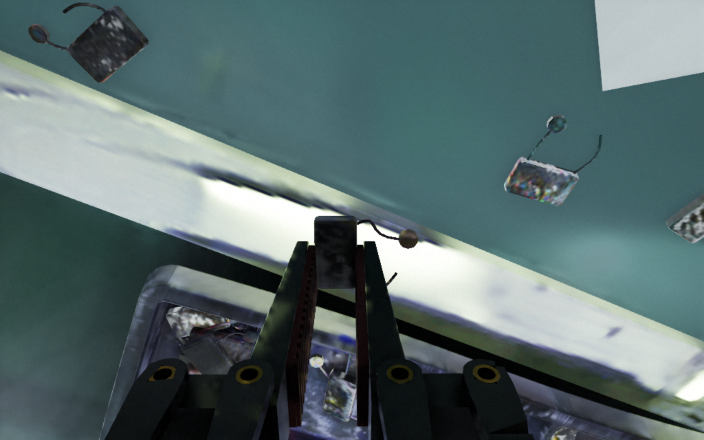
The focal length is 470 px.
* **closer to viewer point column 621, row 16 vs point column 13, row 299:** Point column 621, row 16.
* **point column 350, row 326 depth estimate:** 22.3cm.
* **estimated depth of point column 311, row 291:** 15.6cm.
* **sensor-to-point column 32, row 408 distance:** 38.4cm.
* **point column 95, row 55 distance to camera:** 19.0cm.
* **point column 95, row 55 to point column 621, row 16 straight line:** 20.1cm.
